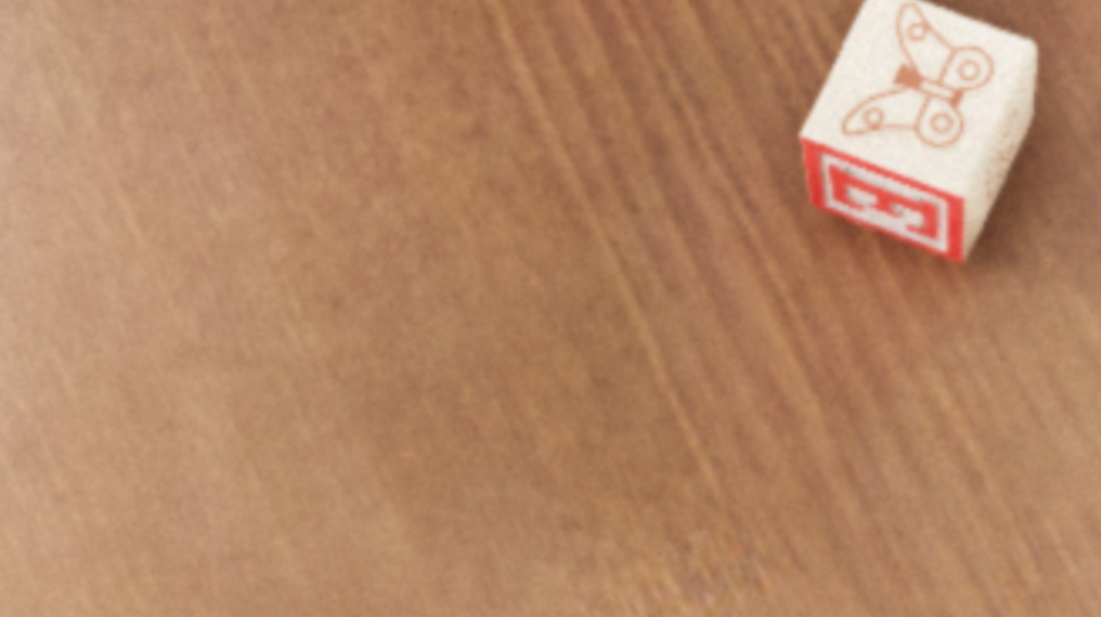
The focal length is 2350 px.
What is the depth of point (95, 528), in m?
0.415
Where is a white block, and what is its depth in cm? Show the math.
Position in the image: (924, 98)
Opposite edges: (875, 227), (960, 17)
Size in pixels = sqrt((960 - 875)**2 + (227 - 17)**2) = 227 px
Actual size ~ 4.0 cm
Depth = focal length * actual size / size in pixels = 2350 * 4.0 / 227 = 41.4 cm
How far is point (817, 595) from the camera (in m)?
0.396
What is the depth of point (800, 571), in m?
0.398
